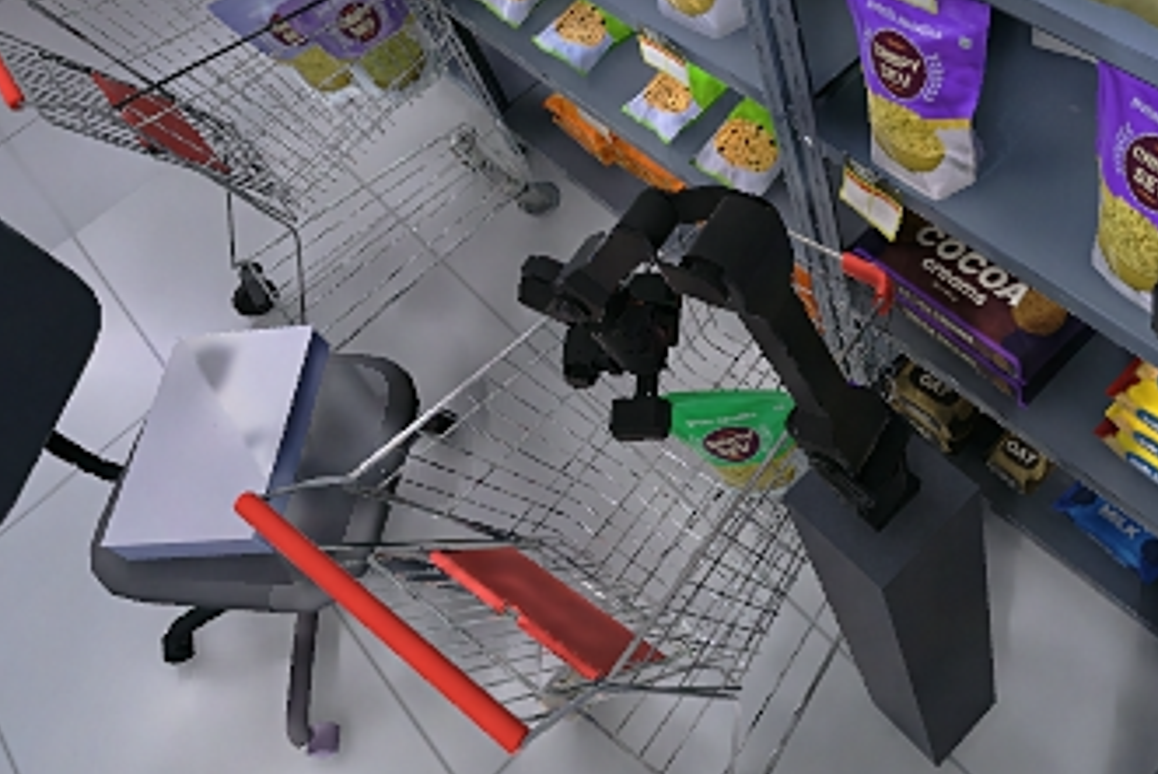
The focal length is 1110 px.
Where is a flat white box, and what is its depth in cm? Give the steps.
Position in the image: (225, 411)
Edges: (185, 556), (248, 329)
Span in the image = √((248 - 185)² + (556 - 329)²) = 236 px
Actual span ≈ 36.8 cm
Depth = focal length · actual span / span in the image = 1110 · 36.8 / 236 = 173.1 cm
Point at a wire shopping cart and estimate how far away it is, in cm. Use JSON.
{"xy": [561, 628], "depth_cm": 127.1}
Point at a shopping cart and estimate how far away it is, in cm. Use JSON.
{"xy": [463, 145], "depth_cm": 255.7}
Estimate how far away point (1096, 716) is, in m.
1.741
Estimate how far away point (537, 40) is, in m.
2.069
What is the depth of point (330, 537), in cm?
163.3
